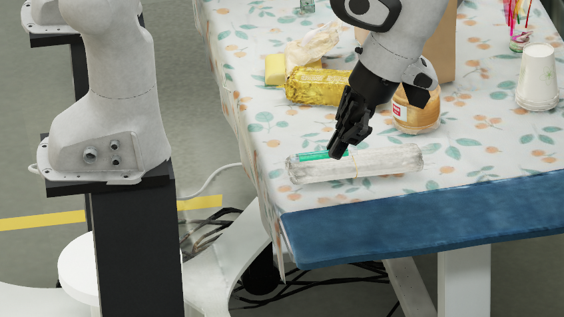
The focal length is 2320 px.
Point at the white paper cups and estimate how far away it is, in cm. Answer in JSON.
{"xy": [530, 84], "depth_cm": 392.8}
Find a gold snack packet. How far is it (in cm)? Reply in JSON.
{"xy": [323, 89], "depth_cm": 397.5}
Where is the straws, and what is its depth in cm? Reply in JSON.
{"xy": [365, 159], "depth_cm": 376.9}
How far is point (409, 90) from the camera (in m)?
3.65
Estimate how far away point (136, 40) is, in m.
3.70
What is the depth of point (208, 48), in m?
4.34
